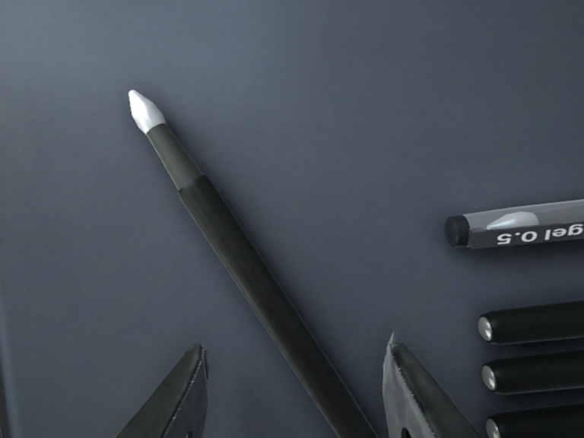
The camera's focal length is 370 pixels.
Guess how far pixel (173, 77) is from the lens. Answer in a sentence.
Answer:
The estimated depth of pixel (173, 77) from the camera is 0.114 m.
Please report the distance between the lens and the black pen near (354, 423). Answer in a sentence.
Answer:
The range from the camera to the black pen near (354, 423) is 0.111 m.
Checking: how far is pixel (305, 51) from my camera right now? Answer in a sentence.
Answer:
Pixel (305, 51) appears at a camera distance of 0.114 m.
